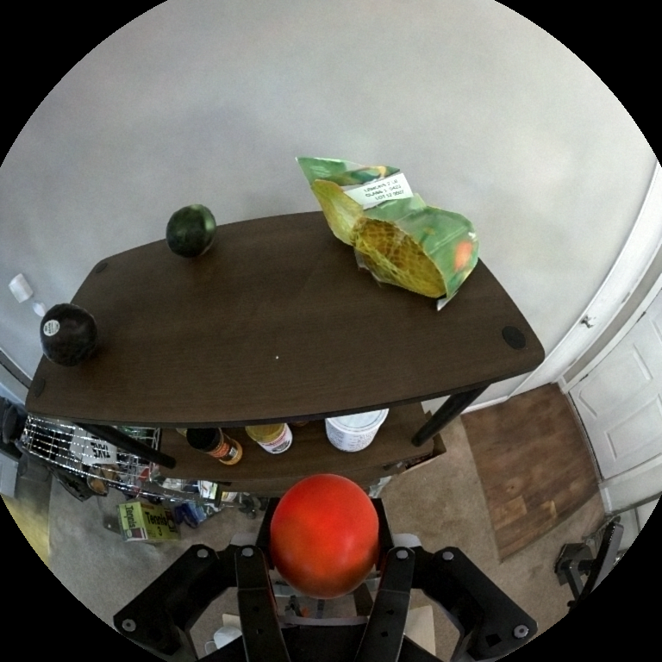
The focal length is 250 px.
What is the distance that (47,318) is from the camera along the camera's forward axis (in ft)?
0.438

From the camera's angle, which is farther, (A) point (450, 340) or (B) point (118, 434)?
(B) point (118, 434)

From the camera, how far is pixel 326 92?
28.3 cm

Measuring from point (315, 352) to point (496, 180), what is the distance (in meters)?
0.567

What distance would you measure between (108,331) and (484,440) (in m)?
1.956

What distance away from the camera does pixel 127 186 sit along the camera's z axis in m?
0.325

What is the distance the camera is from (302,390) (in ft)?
0.562

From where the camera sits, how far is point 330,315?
0.702 ft

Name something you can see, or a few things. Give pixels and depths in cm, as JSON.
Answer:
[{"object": "avocado", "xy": [189, 240], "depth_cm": 24.0}, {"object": "spice bottle", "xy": [222, 452], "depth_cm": 38.5}, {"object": "tomato", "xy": [316, 515], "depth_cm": 8.3}, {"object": "yellow-green box", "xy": [145, 522], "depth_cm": 82.3}]

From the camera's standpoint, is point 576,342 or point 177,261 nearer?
point 177,261

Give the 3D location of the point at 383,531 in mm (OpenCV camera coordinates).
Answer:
(24, 91, 89)

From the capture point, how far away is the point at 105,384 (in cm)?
16.8

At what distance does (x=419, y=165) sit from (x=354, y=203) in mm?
296

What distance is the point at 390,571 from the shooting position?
0.207ft

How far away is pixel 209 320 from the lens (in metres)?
0.214

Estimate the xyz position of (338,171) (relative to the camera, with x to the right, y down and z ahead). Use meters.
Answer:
(0.008, -0.181, 0.249)

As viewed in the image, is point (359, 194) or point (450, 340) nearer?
point (450, 340)

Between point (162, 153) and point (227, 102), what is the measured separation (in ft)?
0.484
